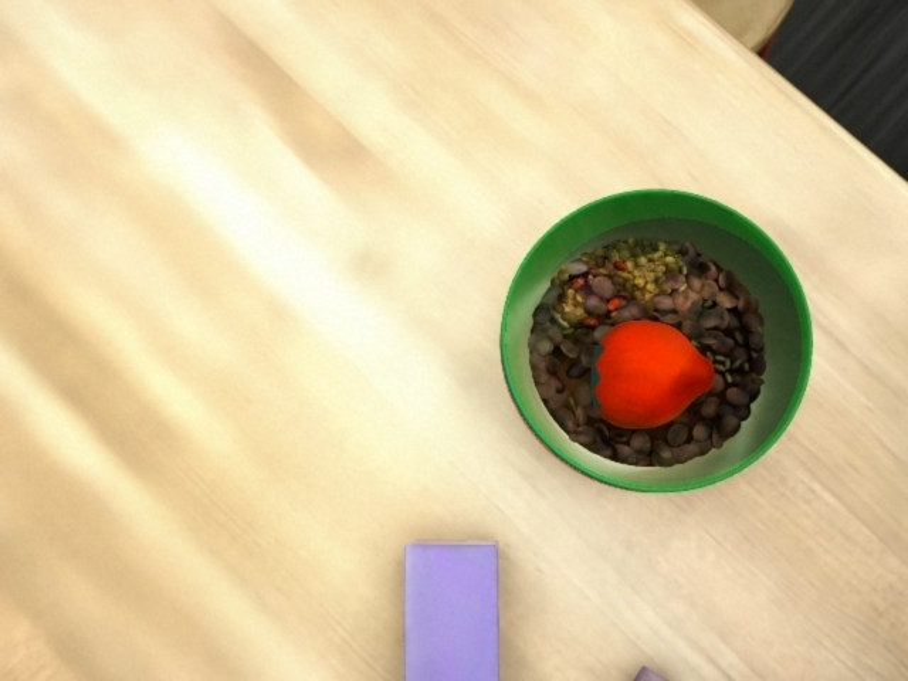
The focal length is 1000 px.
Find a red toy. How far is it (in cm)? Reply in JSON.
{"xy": [634, 393], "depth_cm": 38.5}
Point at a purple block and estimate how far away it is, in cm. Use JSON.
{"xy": [466, 609], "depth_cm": 40.5}
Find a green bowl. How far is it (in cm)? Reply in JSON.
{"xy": [762, 261], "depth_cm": 40.3}
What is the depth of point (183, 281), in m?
0.474
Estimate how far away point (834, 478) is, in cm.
44.0
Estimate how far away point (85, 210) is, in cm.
48.2
